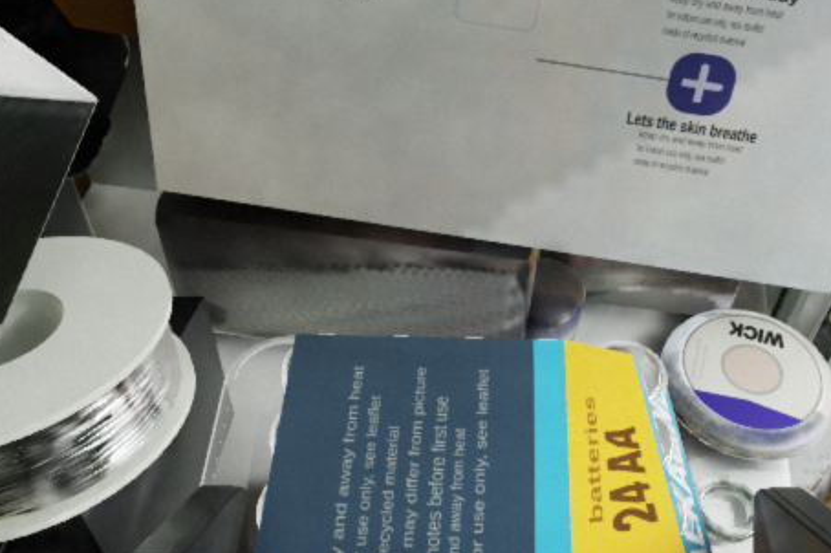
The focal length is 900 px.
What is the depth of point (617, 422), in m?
0.161
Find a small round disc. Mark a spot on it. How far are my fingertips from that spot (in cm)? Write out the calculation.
Where the fingertips would meet: pixel (497, 512), depth ≈ 16.7 cm
Small round disc: pixel (762, 398), depth ≈ 21.5 cm
Ahead = object depth - fingertip depth = 21.5 - 16.7 = 4.8 cm
Right of the fingertips ≈ 6.6 cm
Down from the fingertips ≈ -1.4 cm
Total distance = √(ahead² + right² + down²) = √(4.8² + 6.6² + (-1.4)²) = 8.3 cm
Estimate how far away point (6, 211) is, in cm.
13.5
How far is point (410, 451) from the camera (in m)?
0.155
